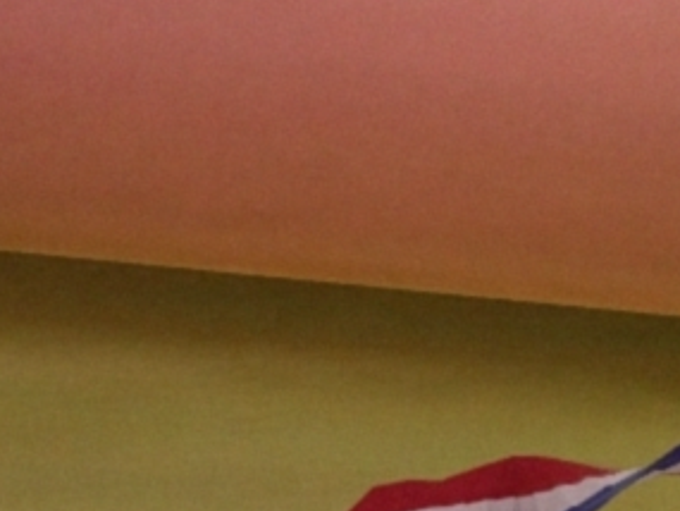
Q1. Is it pixel 437,505 or pixel 118,101 that's closer to the camera?
A1. Pixel 437,505

Q2. What's the length of the vector from pixel 180,8 to pixel 371,280?
A2. 1.5 inches

Q3. How far do you reckon pixel 576,96 is from pixel 437,505?
A3. 4.5 inches

Q4. From where this photo was taken, how far away is pixel 576,96?
A4. 21.8 inches

Q5. How far off is pixel 371,280 from whoever took this picture?
A5. 22.7 inches

